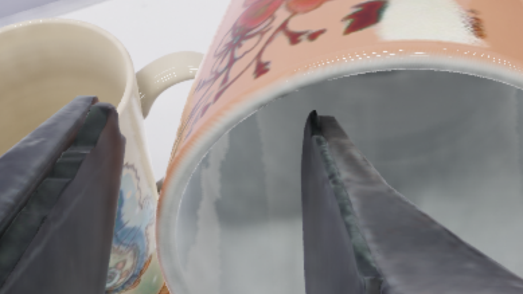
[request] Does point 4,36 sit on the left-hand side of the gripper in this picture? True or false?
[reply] True.
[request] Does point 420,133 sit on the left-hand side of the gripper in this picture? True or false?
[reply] False.
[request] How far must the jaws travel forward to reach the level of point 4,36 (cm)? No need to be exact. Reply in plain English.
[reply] The axial distance from the jaws to point 4,36 is 17 centimetres.
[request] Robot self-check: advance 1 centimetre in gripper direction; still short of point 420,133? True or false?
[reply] True.
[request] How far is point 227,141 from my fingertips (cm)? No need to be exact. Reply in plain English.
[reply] The gap between the jaw tips and point 227,141 is about 4 centimetres.
